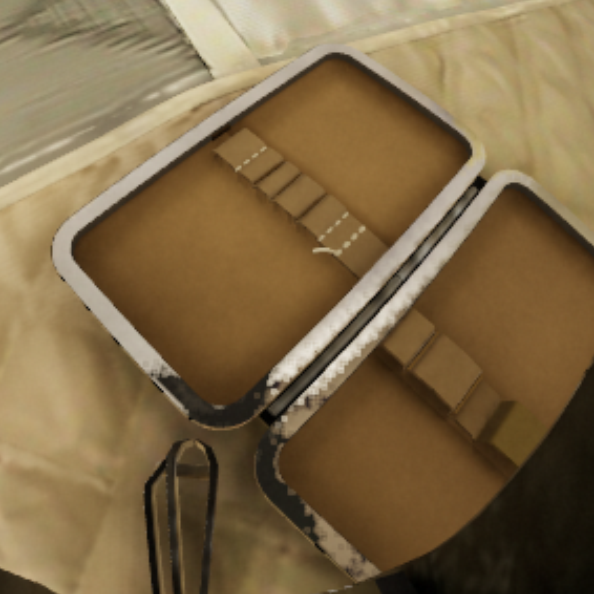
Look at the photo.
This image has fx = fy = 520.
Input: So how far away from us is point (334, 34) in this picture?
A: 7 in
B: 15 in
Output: A
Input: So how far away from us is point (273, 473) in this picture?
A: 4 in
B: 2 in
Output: A
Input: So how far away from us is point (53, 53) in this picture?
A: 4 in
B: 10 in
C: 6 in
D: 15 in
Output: C
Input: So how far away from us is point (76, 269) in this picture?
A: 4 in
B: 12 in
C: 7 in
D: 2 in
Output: A
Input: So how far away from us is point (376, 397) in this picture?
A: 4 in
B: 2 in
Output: A
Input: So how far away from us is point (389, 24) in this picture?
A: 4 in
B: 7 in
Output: B
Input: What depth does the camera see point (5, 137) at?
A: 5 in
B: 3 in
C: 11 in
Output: A
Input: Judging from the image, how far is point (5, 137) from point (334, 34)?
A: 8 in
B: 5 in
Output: B
